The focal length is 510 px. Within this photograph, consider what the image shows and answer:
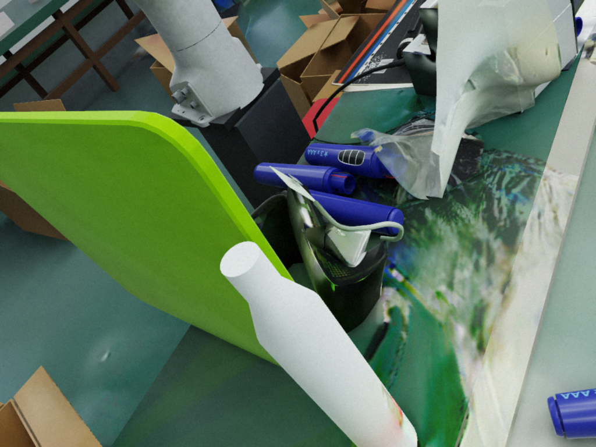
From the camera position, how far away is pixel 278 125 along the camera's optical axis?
1.015 m

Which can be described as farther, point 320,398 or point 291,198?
point 291,198

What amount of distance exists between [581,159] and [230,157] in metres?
0.682

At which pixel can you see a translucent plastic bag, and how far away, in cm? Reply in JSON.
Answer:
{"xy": [498, 45], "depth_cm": 44.6}

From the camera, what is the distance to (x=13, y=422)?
1.000 m

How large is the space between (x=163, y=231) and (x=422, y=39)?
0.499 m

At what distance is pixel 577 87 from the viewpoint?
2.055 ft

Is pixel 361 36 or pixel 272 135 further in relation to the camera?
pixel 361 36

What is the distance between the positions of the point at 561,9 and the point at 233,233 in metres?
0.532

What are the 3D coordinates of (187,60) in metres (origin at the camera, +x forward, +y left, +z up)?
(0.899, 0.196, 0.290)

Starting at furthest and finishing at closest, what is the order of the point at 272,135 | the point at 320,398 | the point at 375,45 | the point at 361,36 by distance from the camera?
the point at 361,36
the point at 272,135
the point at 375,45
the point at 320,398

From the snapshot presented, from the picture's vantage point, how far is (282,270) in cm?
34.0

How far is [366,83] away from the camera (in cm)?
84.1

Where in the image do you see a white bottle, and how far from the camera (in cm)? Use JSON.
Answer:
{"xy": [355, 389], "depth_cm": 33.3}

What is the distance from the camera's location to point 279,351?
0.964 ft

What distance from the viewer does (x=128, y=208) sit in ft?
1.278

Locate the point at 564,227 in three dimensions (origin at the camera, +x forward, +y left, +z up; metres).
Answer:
(0.502, -0.265, -0.004)

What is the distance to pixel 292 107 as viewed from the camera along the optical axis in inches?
40.67

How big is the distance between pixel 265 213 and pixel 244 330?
158 mm
